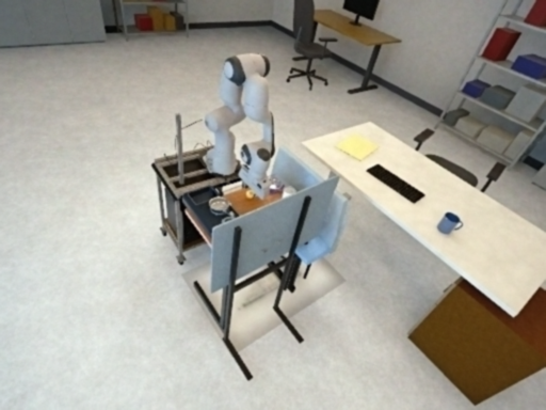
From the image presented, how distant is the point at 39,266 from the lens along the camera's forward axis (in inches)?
80.74

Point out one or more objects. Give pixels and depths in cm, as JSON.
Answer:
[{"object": "silver pot", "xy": [217, 206], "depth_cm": 161.6}, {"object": "computer keyboard", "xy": [397, 182], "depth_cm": 201.5}, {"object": "mug", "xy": [448, 221], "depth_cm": 169.8}]

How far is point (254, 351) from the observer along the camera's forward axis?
6.109 ft

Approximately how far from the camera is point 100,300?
1.948 meters

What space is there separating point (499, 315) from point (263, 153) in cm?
137.6

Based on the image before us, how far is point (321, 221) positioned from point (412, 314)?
41.93 inches

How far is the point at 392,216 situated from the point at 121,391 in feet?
5.509

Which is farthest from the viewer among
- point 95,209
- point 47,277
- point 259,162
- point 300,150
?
point 300,150

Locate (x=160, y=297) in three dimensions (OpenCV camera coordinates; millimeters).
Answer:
(-700, 574, 2019)

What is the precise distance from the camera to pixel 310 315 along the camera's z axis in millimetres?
2082

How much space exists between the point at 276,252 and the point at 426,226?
84.3 cm

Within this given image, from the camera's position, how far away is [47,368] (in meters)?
1.647

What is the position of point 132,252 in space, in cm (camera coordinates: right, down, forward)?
(-96.2, 32.6, 222.9)

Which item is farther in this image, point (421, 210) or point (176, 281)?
point (176, 281)

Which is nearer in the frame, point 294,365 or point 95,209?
point 294,365

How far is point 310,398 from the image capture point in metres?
1.727

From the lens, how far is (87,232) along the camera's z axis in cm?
229.6

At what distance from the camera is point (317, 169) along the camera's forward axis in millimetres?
3275
